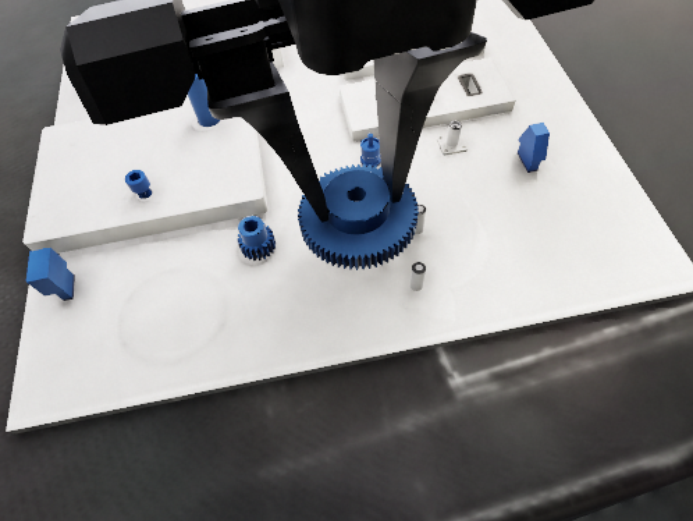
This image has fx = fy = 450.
range pixel x=159, y=421 to the small blue block near x=537, y=134 - 27.3 centimetres
distance from camera to the small blue gear near x=253, y=234 - 26.4 centimetres
depth reading for the small blue block near x=537, y=134 - 28.6 centimetres
the large blue gear near x=375, y=218 distance to camera - 22.3 centimetres
